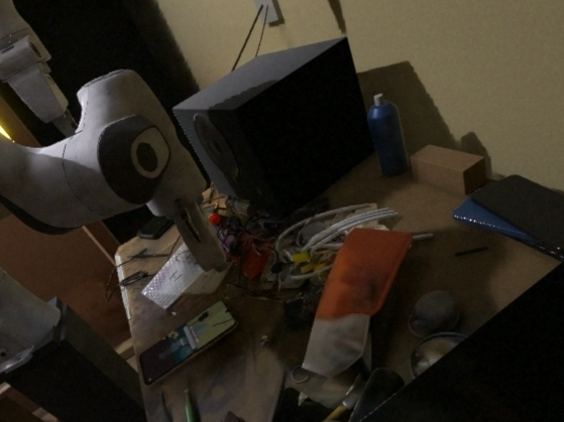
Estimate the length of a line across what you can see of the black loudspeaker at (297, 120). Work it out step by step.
True span ≈ 39.2 cm
Endpoints: (209, 174), (359, 84)
Span in pixels = √((359 - 209)² + (174 - 84)²) = 175 px
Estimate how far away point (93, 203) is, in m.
0.381
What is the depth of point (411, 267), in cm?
50.7
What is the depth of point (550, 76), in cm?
50.4
